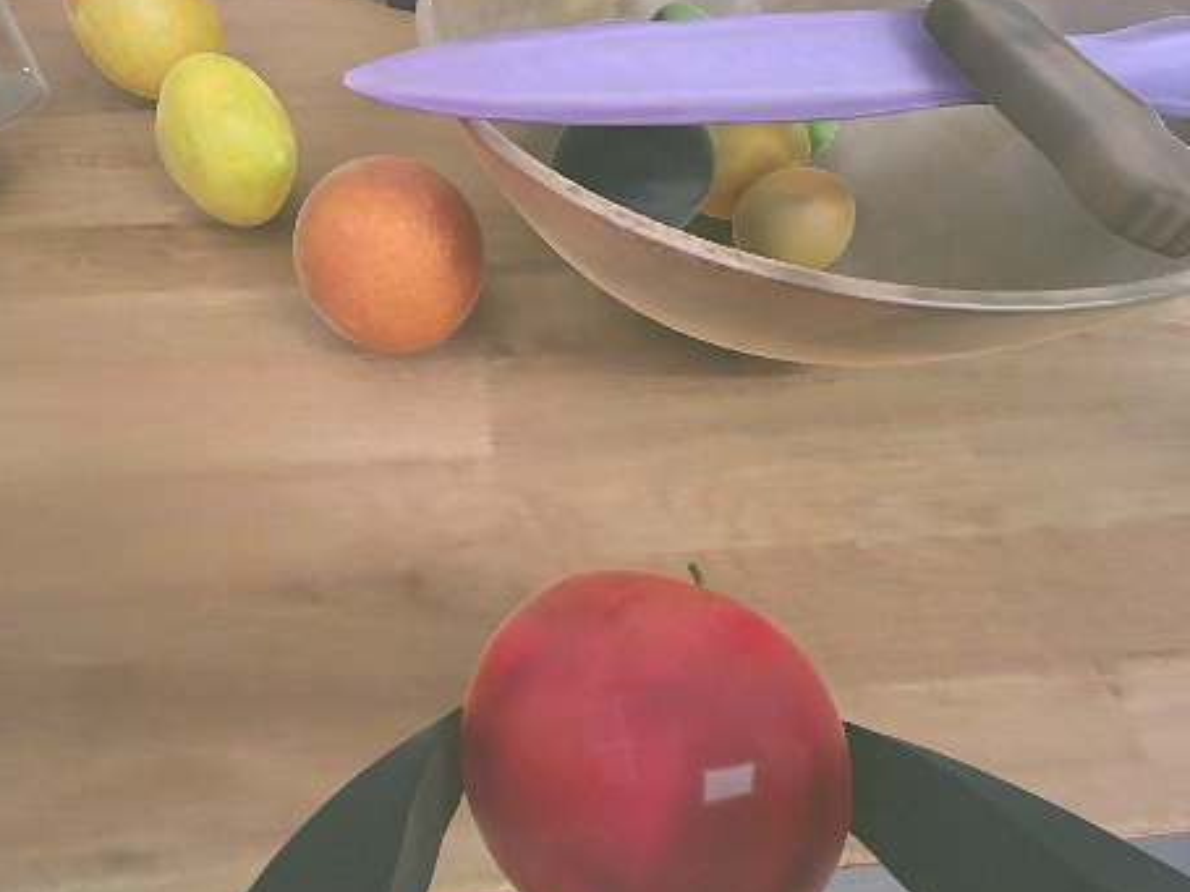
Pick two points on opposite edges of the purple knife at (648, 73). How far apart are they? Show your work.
True span ~ 19.6 cm
Edge pixels: (342, 87), (948, 61)
Apparent span = sqrt((948 - 342)**2 + (87 - 61)**2) = 607 px
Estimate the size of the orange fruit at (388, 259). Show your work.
True span ~ 7.4 cm
Edge pixels: (388, 156), (388, 353)
Apparent span = 353 - 156 = 197 px
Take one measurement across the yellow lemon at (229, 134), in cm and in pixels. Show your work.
True span ~ 6.2 cm
Edge pixels: (179, 185), (271, 93)
Apparent span = sqrt((271 - 179)**2 + (185 - 93)**2) = 130 px
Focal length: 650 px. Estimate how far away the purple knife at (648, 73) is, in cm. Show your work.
Depth = focal length * true span / apparent span = 650 * 19.6 / 607 = 21.0 cm
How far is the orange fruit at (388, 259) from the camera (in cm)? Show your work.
Depth = focal length * true span / apparent span = 650 * 7.4 / 197 = 24.4 cm
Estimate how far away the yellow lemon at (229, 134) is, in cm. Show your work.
Depth = focal length * true span / apparent span = 650 * 6.2 / 130 = 31.0 cm
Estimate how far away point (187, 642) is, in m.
0.223
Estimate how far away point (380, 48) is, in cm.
45.2
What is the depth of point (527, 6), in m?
0.309
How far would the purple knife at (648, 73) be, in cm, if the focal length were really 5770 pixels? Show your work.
Depth = focal length * true span / apparent span = 5770 * 19.6 / 607 = 186.3 cm
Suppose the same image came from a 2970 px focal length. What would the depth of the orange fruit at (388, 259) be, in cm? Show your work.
Depth = focal length * true span / apparent span = 2970 * 7.4 / 197 = 111.6 cm
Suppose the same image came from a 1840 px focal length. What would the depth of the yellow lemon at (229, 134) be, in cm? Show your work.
Depth = focal length * true span / apparent span = 1840 * 6.2 / 130 = 87.8 cm
